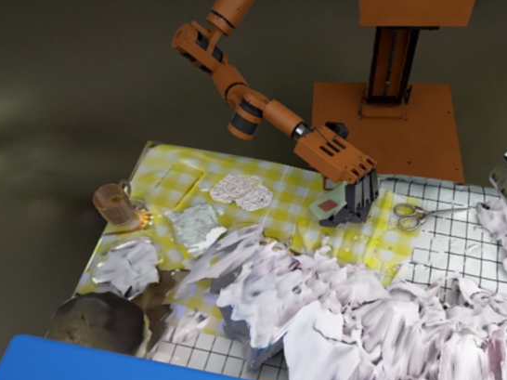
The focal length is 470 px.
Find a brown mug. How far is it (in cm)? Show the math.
Pixel: (116, 201)
Edges: (108, 184), (121, 225)
Span in pixels = √((121 − 108)² + (225 − 184)²) = 43 px
Real span ≈ 11.0 cm
Distance from the camera = focal length × real span ÷ span in pixels = 470 × 11.0 ÷ 43 = 120.2 cm
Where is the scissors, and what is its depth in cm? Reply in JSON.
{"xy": [436, 213], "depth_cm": 119.4}
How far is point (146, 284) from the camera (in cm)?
111.2
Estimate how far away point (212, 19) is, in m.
1.264
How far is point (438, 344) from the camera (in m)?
0.856
